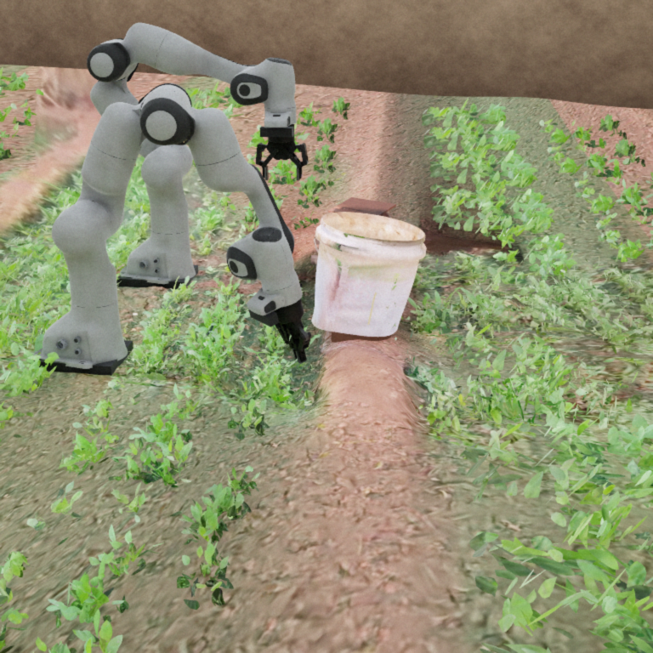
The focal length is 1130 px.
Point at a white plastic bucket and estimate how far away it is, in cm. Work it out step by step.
Pixel: (383, 258)
Edges: (316, 268), (414, 280)
Size in pixels = √((414 - 316)² + (280 - 268)²) = 99 px
Actual size ≈ 23.9 cm
Distance from the camera = focal length · actual size / size in pixels = 1130 · 23.9 / 99 = 272.8 cm
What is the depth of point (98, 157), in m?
2.54
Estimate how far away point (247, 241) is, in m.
2.64
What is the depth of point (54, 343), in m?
2.73
